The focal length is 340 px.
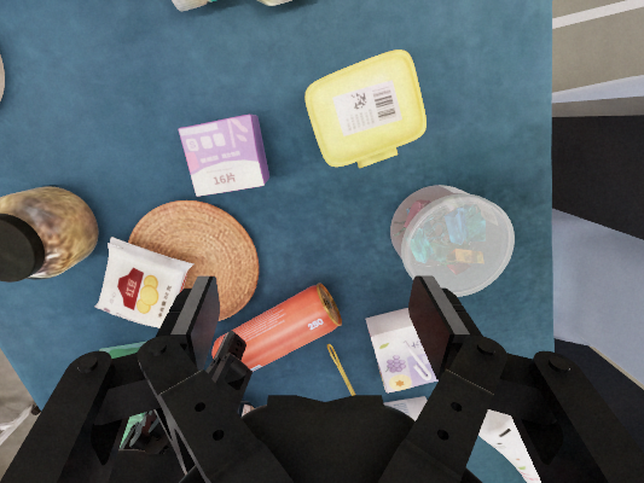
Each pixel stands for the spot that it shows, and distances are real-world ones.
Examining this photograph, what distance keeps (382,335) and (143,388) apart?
1.051ft

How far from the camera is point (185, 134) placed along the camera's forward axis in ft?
0.979

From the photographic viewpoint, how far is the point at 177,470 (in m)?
0.209

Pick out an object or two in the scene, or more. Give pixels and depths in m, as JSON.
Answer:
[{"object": "white snack packet", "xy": [134, 298], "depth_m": 0.358}, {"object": "clear jar", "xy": [54, 213], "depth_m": 0.310}, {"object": "purple box", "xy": [227, 166], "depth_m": 0.310}, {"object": "red orange can", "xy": [277, 329], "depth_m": 0.367}]

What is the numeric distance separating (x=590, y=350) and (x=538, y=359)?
2.744 ft

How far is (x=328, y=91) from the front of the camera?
10.43 inches

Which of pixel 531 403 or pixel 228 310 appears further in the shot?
pixel 228 310

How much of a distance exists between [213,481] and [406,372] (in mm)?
380

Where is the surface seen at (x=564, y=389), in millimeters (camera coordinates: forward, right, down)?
(96, 65, 40)

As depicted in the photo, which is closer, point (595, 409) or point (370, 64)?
point (595, 409)

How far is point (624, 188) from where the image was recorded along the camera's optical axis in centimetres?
43.2

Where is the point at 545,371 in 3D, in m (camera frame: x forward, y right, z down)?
(0.101, 0.063, 0.037)

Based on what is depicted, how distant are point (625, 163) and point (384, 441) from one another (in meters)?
0.503

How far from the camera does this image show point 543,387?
0.325 ft

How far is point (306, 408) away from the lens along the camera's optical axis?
0.087 metres

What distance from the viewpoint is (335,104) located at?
0.269 meters

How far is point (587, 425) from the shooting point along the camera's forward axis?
0.087m

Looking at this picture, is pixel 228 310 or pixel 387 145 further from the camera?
pixel 228 310
